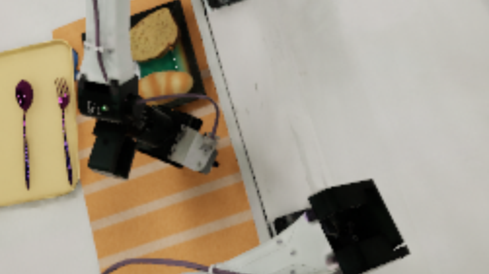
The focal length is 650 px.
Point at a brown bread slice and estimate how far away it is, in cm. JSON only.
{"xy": [152, 41], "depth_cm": 120.6}
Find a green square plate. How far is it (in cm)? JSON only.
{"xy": [188, 65], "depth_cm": 119.5}
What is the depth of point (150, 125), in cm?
100.7
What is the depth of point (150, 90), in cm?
116.8
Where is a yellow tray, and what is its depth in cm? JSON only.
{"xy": [43, 156], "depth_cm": 122.5}
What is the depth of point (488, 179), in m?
1.039
